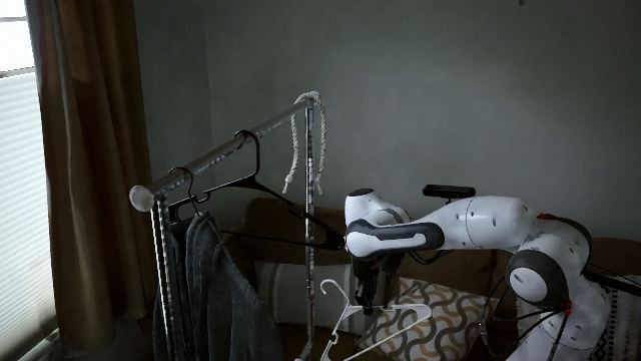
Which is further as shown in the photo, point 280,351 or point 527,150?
point 527,150

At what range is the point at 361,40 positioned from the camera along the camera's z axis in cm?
253.7

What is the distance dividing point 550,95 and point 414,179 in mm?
763

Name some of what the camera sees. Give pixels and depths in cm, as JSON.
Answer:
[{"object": "white clothes hanger", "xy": [424, 315], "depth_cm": 135.4}, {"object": "clothes rack", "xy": [145, 196], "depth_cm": 70.8}, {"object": "black clothes hanger", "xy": [332, 235], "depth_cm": 102.7}, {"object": "white rope", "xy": [314, 96], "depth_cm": 135.6}]

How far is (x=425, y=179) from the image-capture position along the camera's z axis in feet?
8.814

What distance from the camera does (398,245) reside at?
3.682 feet

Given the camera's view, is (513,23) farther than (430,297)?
Yes

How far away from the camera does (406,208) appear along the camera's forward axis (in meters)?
2.766

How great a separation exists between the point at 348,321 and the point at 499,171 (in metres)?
1.056

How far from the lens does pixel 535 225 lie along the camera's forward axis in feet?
3.257

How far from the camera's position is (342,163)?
2.780 metres

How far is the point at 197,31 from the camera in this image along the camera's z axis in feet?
8.734

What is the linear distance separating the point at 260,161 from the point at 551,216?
80.66 inches

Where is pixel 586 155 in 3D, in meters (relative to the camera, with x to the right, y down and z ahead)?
(1.261, -0.116, 2.437)

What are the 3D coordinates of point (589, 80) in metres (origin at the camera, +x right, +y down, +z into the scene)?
(1.218, -0.451, 2.328)

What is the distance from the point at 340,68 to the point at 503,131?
86.4 cm

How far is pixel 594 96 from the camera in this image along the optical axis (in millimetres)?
2344

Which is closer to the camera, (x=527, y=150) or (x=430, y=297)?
(x=430, y=297)
